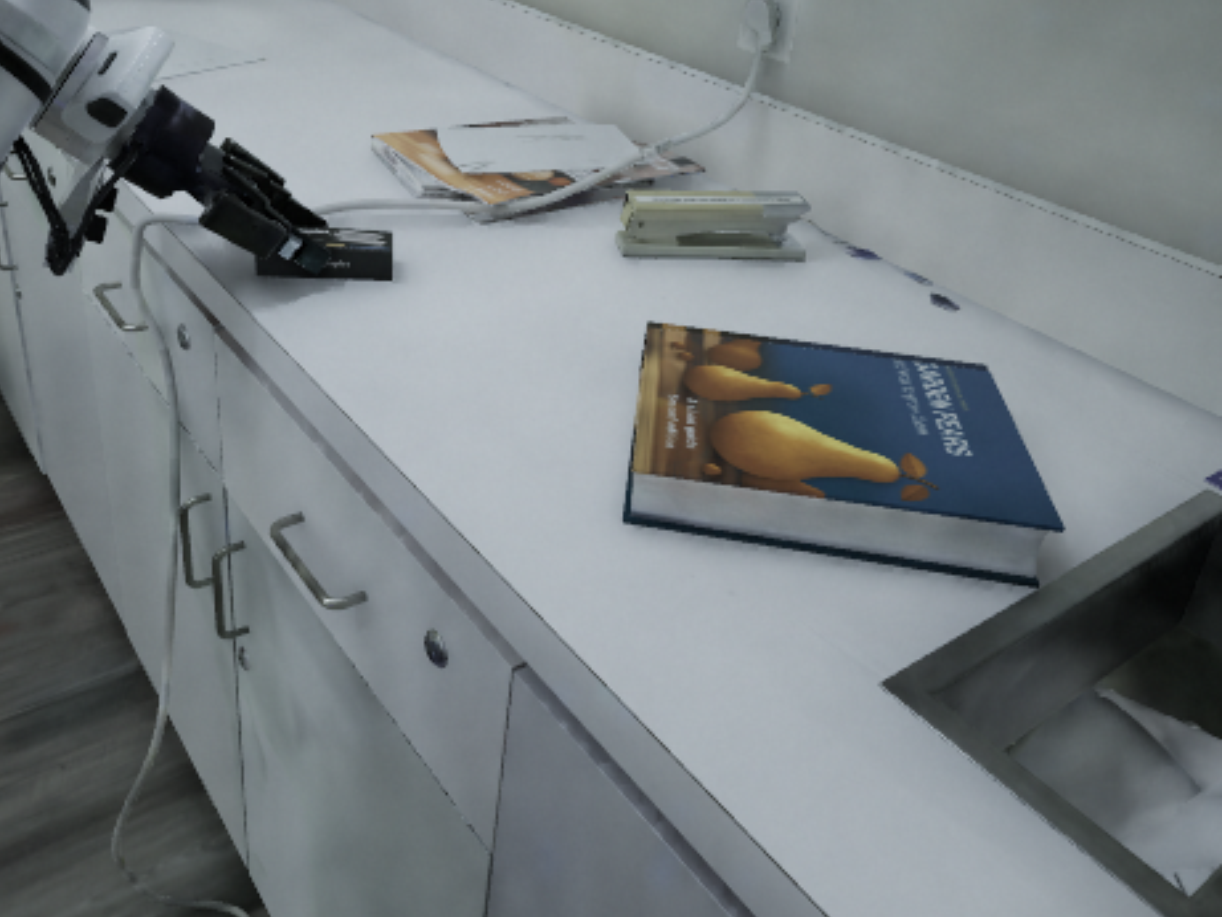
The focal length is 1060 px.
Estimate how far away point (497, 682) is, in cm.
60.5
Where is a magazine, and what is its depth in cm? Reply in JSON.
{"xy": [430, 160], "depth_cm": 108.1}
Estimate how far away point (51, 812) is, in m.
1.40
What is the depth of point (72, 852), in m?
1.35
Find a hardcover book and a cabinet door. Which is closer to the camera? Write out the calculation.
Hardcover book: pixel (950, 446), depth ≈ 64.7 cm
Cabinet door: pixel (348, 825), depth ≈ 88.7 cm
Depths: 64.7 < 88.7
Closer to the camera: hardcover book
